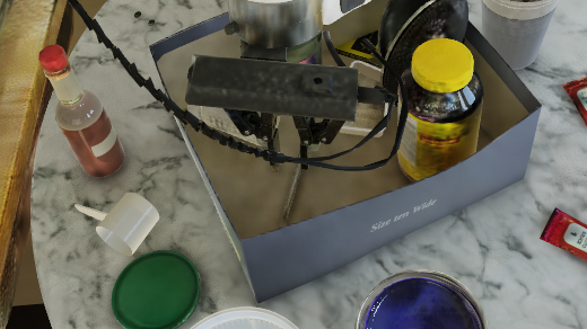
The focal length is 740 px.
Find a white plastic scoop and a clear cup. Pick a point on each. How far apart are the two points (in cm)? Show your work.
White plastic scoop: pixel (126, 216), depth ≈ 73.7 cm
Clear cup: pixel (500, 24), depth ≈ 80.8 cm
Offset in the image plane ≈ 43.9 cm
Depth offset = 80.8 - 73.7 = 7.1 cm
Distance = sqrt(offset in the image plane^2 + depth offset^2) = sqrt(43.9^2 + 7.1^2) = 44.5 cm
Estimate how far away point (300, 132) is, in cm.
72.9
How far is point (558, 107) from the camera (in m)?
0.822
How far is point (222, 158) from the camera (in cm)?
82.3
